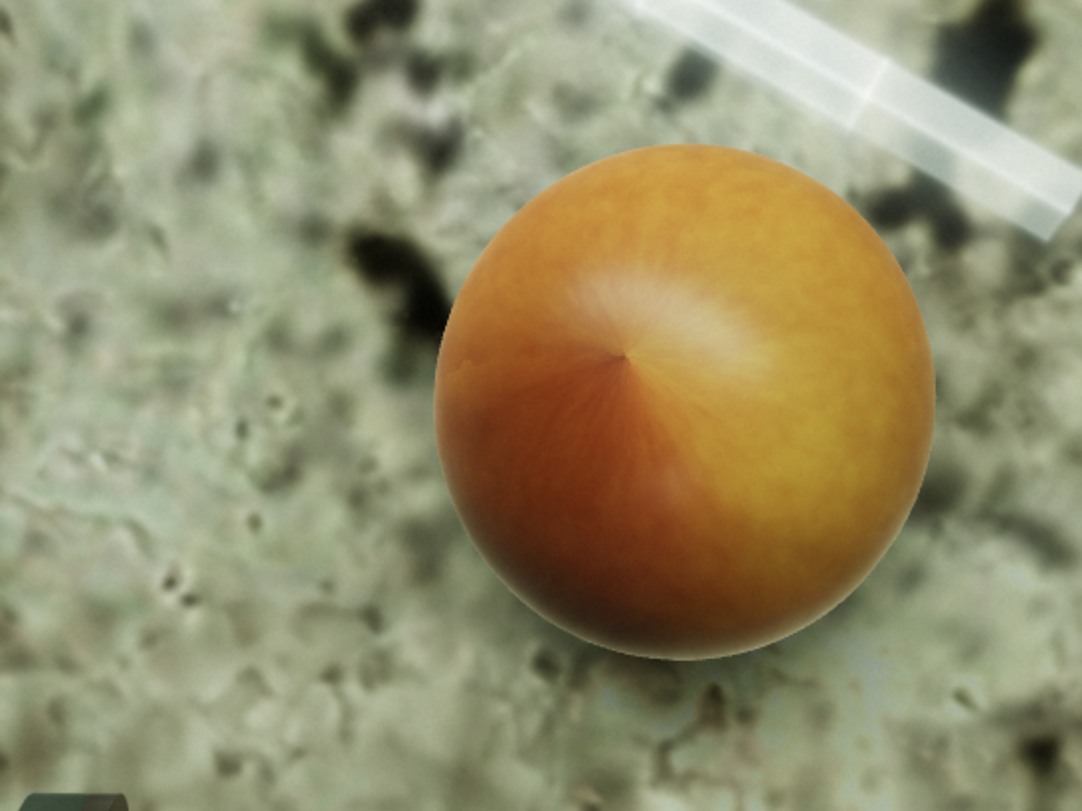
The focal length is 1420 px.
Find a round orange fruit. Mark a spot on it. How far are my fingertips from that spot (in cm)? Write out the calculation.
Where the fingertips would meet: at (651, 778), depth: about 13.2 cm
Round orange fruit: at (639, 436), depth: about 14.8 cm
Forward = object depth - fingertip depth = 14.8 - 13.2 = 1.6 cm
Right of the fingertips: about -0.1 cm
Down from the fingertips: about -3.1 cm
Total distance = sqrt(forward^2 + right^2 + down^2) = sqrt(1.6^2 + (-0.1)^2 + (-3.1)^2) = 3.5 cm
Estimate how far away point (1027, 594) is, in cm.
19.8
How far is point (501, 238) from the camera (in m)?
0.17
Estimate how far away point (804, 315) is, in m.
0.15
